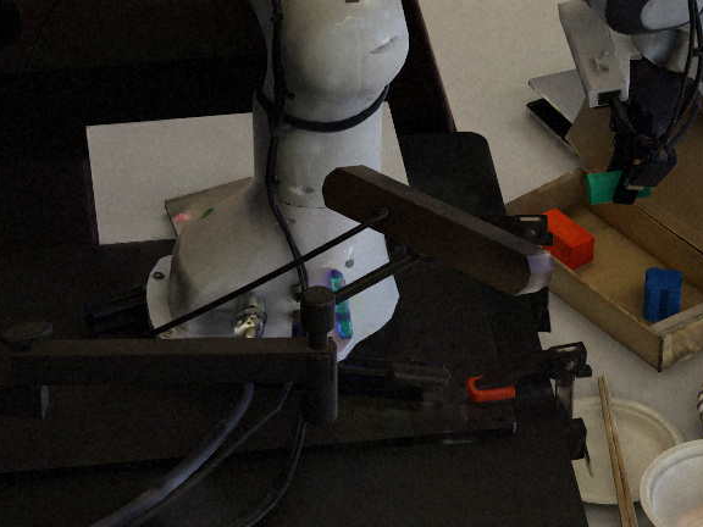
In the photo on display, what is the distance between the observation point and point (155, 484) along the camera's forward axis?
105.34 inches

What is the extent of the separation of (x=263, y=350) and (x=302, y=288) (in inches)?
22.26

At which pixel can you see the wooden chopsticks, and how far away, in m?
(626, 491), 2.893 m

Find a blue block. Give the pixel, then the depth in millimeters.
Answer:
(669,292), 3094 millimeters

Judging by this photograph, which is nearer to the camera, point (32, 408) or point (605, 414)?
point (32, 408)

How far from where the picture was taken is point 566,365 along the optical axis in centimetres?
278.8

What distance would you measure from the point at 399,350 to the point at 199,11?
2.02 m

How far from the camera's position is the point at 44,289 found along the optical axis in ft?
9.54

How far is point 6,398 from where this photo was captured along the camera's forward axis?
7.218 ft

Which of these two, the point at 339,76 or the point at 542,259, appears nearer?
the point at 542,259

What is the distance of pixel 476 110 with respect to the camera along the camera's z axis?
3.41 meters

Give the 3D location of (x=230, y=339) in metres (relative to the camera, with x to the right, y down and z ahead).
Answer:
(-0.083, 0.052, 2.191)

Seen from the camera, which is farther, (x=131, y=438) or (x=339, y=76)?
(x=131, y=438)

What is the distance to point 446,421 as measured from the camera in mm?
2765

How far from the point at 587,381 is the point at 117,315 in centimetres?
48.4

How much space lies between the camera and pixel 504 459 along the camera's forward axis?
2.74m

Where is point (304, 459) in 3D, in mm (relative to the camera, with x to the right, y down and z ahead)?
(-40, 168, 2743)

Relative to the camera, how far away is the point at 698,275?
3152 mm

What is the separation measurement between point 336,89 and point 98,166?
21.53 inches

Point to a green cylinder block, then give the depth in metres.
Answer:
(598, 184), 3.093 metres
